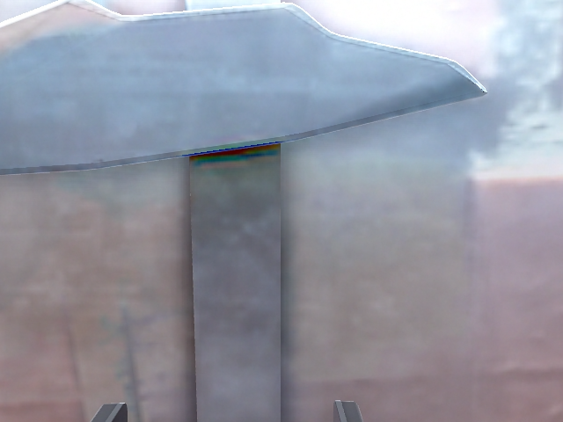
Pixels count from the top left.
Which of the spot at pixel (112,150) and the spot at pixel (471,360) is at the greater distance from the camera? spot at pixel (471,360)
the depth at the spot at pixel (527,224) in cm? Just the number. 17.7
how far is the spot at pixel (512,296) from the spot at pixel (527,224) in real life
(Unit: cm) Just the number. 2.8
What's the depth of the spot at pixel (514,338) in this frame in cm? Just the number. 18.8
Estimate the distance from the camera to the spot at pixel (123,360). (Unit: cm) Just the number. 18.6
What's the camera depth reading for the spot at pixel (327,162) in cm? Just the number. 17.0
